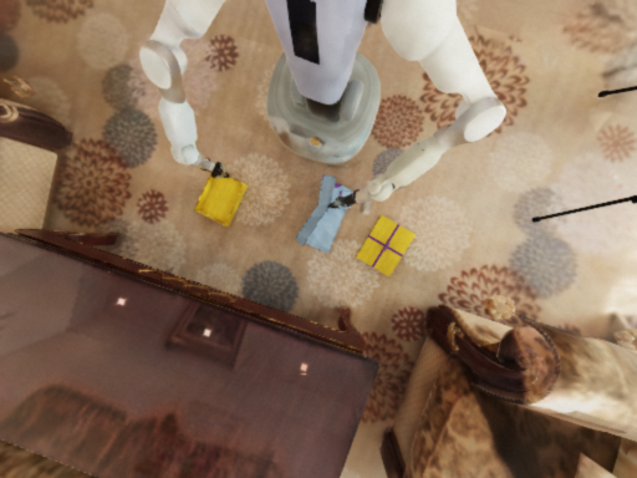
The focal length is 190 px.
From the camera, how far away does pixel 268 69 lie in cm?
115.2

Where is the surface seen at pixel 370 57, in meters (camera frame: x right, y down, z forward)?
(0.307, -1.075, 1.116)

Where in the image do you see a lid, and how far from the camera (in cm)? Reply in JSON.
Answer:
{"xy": [390, 239], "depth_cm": 113.4}

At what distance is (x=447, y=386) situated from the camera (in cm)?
79.6

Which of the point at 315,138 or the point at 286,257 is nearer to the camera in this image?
the point at 315,138

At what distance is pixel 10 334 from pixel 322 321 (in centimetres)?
134.6

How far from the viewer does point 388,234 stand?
3.718 ft

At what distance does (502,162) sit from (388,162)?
65.0 cm

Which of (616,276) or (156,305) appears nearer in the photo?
(156,305)

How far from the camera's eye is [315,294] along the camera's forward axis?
1195mm

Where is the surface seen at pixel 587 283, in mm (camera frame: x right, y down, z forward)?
(1579, 259, 1101)

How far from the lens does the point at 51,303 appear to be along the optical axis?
0.736 m

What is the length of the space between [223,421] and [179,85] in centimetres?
121.1

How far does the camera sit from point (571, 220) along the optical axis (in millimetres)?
1092

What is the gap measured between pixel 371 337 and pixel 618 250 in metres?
1.511

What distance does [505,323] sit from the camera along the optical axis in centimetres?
113.7

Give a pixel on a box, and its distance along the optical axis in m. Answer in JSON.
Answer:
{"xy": [227, 202], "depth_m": 1.197}

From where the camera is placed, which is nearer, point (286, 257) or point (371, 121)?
point (371, 121)

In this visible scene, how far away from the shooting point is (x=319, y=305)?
1.197 m
